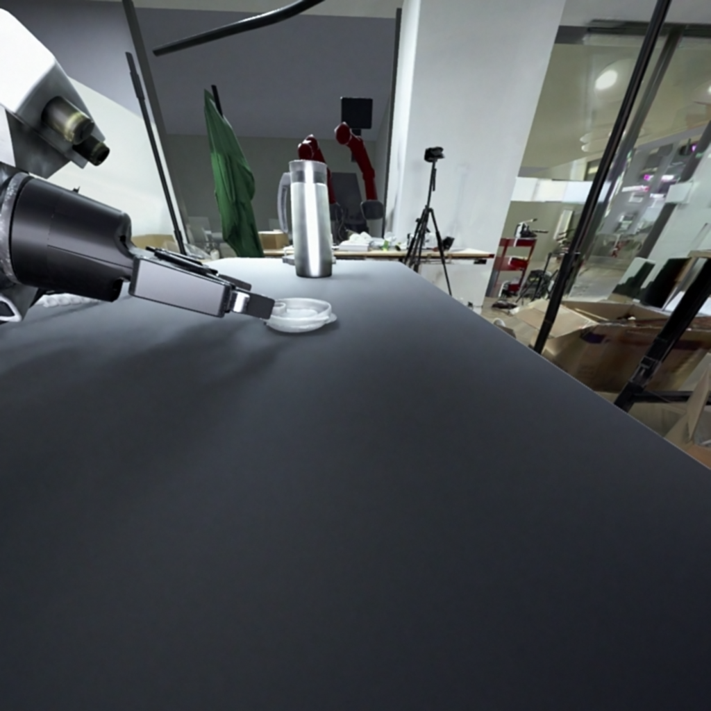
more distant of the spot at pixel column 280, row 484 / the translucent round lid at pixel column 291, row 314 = the translucent round lid at pixel column 291, row 314
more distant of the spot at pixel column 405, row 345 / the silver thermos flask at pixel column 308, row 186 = the silver thermos flask at pixel column 308, row 186
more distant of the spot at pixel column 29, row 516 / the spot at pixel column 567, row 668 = the spot at pixel column 29, row 516
